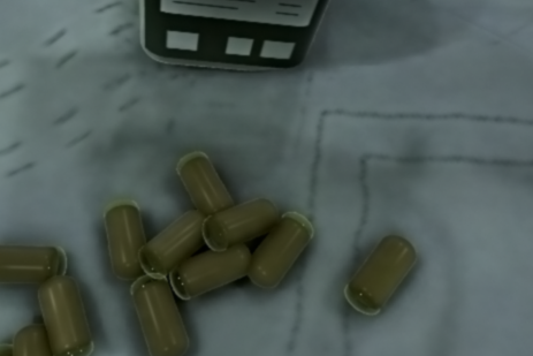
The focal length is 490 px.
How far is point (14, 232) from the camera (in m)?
0.171
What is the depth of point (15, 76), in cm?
19.2
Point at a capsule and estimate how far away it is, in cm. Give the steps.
Location: (170, 334)
Edge pixels: (141, 324), (178, 311)
Size in pixels = sqrt((178 - 141)^2 + (324 - 311)^2) = 39 px
True size ≈ 1.2 cm
Depth = focal length * true size / size in pixels = 490 * 1.2 / 39 = 15.1 cm
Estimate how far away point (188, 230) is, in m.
0.159
